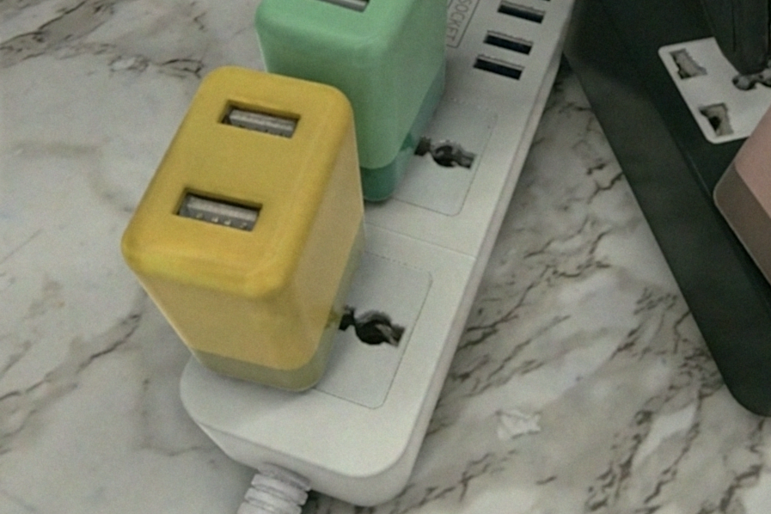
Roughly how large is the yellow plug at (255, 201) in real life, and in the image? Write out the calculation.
Physical size ~ 5.5 cm
Edges: (202, 366), (296, 79)
Apparent size = sqrt((296 - 202)**2 + (366 - 79)**2) = 302 px
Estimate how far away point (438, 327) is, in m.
0.147
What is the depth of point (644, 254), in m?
0.193
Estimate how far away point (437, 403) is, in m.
0.172
